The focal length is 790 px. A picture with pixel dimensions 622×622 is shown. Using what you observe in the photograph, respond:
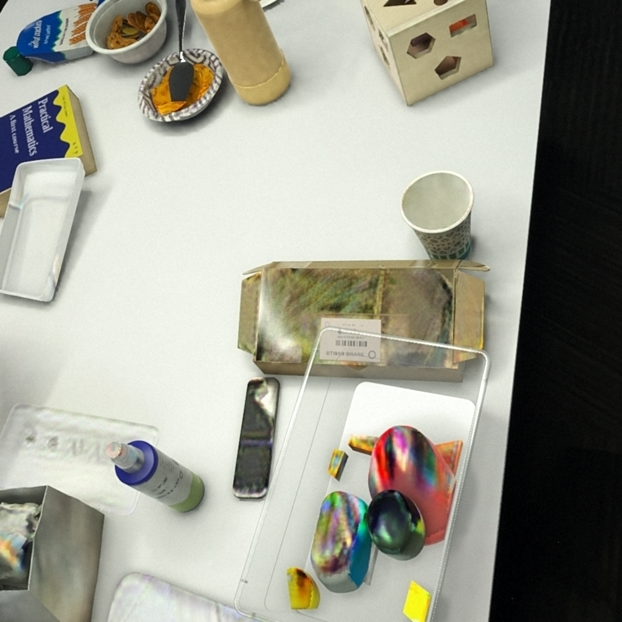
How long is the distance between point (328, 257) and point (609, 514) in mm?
848

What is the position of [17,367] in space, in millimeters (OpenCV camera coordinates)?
(-434, 83, 1163)

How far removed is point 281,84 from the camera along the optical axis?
123.7 centimetres

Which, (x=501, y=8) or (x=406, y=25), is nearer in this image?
(x=406, y=25)

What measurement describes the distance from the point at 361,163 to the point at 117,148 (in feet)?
1.417

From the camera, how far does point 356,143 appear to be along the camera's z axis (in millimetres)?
1167

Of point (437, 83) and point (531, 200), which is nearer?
point (531, 200)

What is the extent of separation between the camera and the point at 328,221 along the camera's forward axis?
111.8cm

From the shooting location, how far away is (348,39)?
1.269 metres

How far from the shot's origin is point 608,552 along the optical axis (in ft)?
4.909

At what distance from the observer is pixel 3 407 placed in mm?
1137

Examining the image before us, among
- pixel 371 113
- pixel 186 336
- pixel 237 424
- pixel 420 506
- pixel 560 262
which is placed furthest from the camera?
pixel 560 262

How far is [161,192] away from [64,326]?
0.257 m

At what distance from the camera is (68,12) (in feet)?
4.863

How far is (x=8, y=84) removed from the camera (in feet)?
4.834

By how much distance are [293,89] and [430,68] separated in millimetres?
241

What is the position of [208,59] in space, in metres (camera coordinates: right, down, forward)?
(-0.168, -0.413, 1.292)
